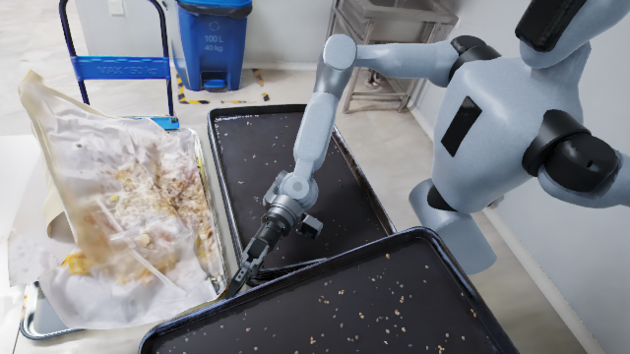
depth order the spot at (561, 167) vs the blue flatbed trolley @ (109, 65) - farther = blue flatbed trolley @ (109, 65)
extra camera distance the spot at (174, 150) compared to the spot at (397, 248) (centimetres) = 30.2
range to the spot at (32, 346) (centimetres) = 69.1
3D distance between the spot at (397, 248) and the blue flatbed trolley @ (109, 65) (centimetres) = 173.3
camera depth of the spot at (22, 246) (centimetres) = 79.1
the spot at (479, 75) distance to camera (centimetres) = 84.4
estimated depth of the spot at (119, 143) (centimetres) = 97.8
